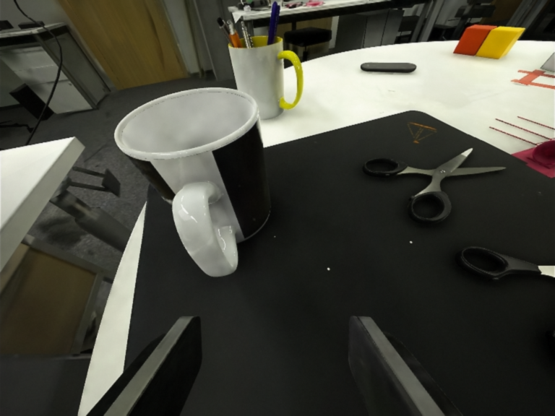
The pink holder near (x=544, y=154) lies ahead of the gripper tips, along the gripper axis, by 149 mm.
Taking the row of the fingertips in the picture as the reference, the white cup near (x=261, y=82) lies above it.
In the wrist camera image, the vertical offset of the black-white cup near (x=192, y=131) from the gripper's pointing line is 110 mm up.
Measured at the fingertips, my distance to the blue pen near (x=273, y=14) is 377 mm.
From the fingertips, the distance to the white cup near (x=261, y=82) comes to 312 mm.
